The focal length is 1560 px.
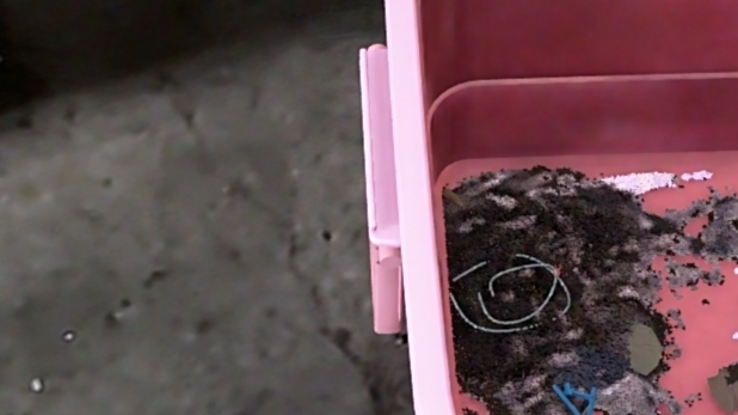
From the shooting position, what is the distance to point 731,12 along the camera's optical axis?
75.2 cm

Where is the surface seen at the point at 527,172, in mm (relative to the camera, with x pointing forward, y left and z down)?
(818, -83, -18)

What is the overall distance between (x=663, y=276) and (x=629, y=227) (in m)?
0.030

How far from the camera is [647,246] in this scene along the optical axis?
79.0cm

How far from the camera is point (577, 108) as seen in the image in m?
0.797

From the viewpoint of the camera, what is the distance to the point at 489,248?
780mm

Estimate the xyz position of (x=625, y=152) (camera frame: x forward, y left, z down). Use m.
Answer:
(0.824, -0.136, -0.029)

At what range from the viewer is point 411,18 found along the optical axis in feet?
1.966

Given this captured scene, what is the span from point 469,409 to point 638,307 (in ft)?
0.327

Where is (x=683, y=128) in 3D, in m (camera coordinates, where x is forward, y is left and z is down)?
(0.814, -0.165, -0.041)

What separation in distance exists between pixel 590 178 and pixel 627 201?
0.027 meters

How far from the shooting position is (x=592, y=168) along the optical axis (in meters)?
0.824

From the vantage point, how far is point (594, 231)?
0.785 metres

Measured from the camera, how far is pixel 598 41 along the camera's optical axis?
0.762 meters

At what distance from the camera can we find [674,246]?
79.2cm

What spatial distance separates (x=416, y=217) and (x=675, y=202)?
0.996 feet

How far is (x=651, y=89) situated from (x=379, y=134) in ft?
0.853
